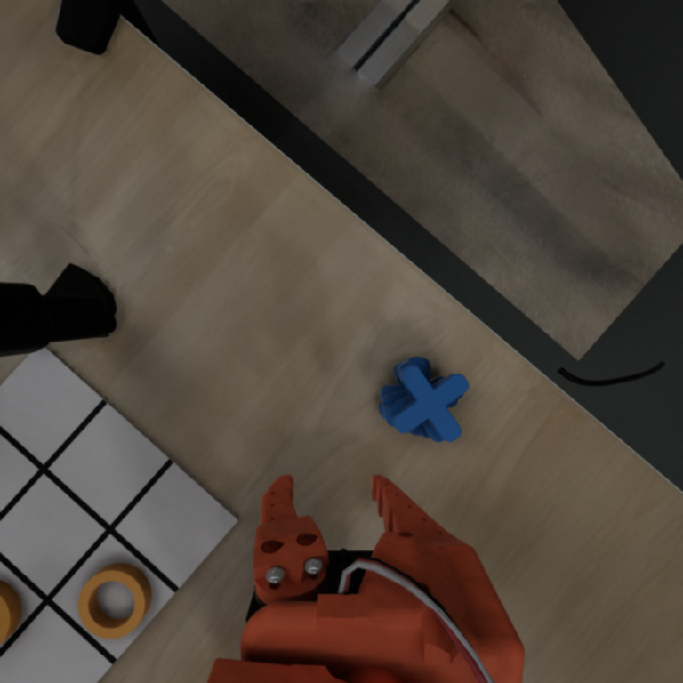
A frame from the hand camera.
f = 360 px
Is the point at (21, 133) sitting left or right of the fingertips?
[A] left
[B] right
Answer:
A
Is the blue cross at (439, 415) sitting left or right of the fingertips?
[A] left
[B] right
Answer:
B
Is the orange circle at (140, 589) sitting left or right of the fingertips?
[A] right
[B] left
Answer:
B
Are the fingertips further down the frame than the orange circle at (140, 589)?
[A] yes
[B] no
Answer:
B
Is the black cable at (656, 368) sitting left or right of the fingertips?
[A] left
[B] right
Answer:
B
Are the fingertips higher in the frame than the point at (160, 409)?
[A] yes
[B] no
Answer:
B
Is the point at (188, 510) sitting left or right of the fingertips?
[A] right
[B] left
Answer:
B
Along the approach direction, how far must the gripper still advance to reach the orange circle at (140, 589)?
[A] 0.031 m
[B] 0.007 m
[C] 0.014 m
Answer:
A
